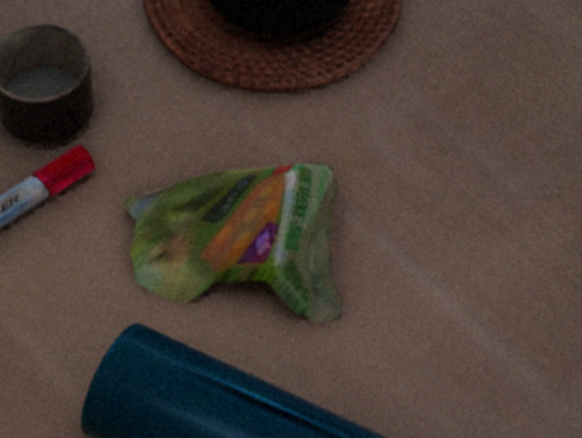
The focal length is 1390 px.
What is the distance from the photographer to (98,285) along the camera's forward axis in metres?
0.753

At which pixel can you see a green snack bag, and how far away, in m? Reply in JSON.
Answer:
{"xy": [288, 244], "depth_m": 0.735}

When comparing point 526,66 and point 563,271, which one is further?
point 526,66

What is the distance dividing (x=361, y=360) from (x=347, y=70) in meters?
0.193

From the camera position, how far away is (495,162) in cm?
81.1

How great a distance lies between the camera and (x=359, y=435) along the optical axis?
0.644m

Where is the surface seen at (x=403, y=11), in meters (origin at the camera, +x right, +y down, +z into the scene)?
(0.069, -0.128, 0.875)

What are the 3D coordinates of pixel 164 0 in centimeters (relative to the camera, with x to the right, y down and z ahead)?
(-7.8, -13.4, 86.4)

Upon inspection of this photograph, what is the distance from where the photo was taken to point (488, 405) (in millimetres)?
721

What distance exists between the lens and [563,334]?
0.746 metres

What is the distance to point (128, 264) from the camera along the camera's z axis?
2.499ft

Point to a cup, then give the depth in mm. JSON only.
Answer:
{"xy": [56, 89], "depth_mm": 821}

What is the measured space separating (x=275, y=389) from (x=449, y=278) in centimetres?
14.7

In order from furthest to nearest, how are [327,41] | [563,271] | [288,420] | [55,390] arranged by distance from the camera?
[327,41], [563,271], [55,390], [288,420]

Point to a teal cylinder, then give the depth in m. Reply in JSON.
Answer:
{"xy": [168, 388], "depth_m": 0.649}

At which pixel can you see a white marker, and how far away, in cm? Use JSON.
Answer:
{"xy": [28, 195], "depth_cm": 76.9}

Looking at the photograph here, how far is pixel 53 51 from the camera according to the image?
0.817 metres

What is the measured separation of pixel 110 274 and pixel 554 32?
317 millimetres

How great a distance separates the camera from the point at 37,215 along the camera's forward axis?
778 mm

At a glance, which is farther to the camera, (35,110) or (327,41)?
(327,41)

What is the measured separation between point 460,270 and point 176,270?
0.156m
